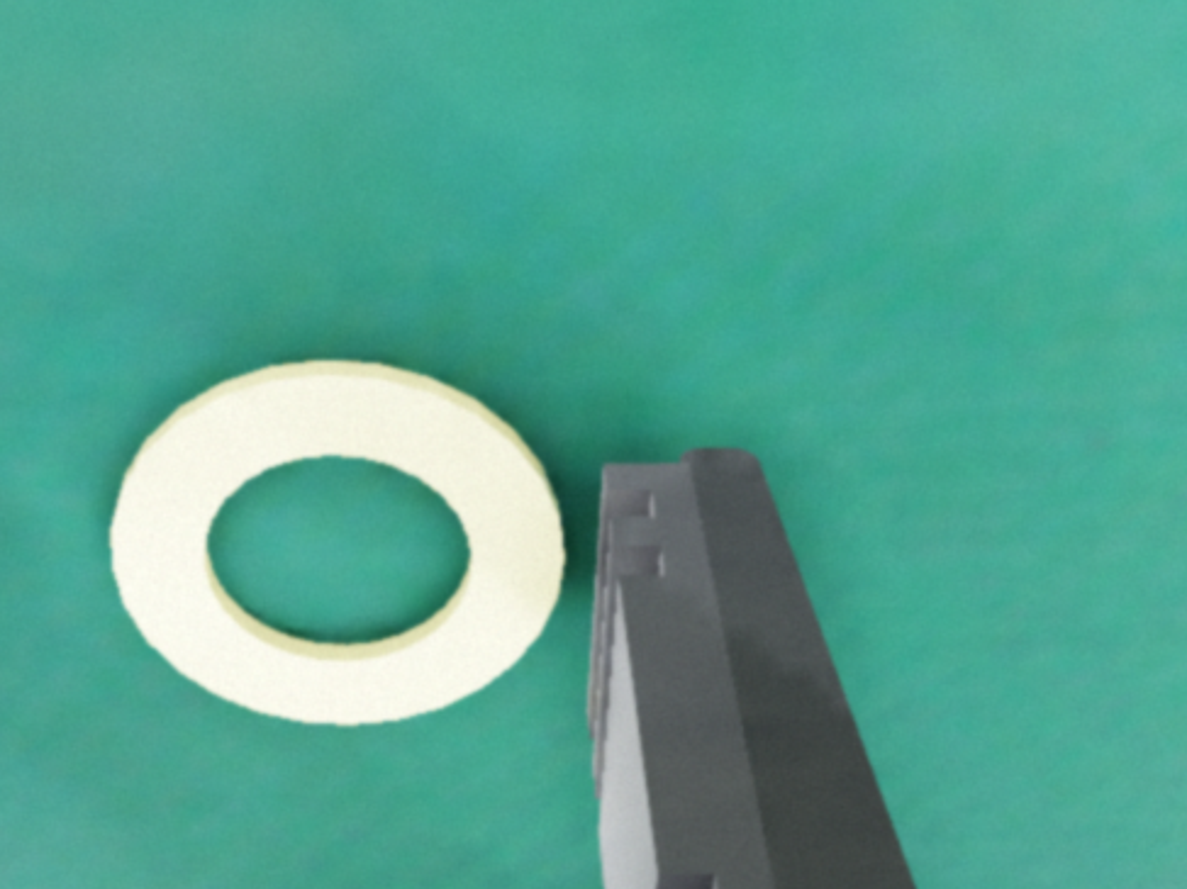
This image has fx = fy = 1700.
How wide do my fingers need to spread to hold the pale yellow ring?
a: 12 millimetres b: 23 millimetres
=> b
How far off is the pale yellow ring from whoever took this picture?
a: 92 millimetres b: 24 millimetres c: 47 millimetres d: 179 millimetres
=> a
